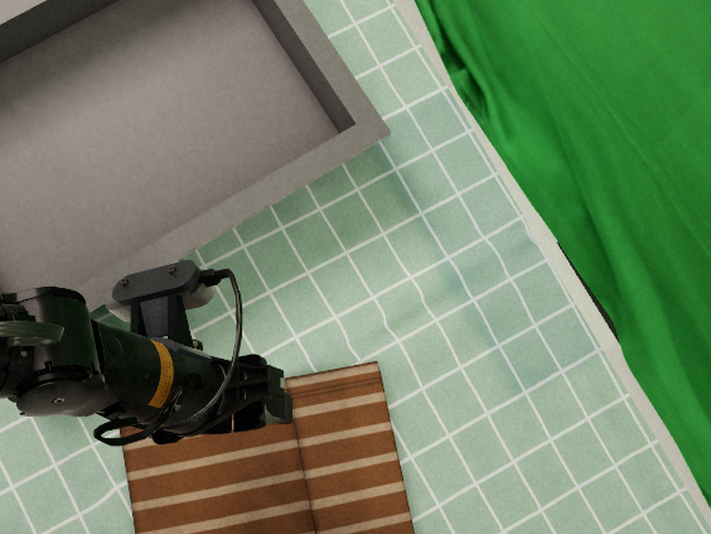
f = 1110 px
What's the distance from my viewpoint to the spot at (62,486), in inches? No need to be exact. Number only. 36
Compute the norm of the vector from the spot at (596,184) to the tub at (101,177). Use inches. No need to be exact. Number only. 17
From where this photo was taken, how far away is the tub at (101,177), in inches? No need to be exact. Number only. 39
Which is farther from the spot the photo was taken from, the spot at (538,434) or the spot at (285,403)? spot at (538,434)
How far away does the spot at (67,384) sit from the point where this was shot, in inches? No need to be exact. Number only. 25
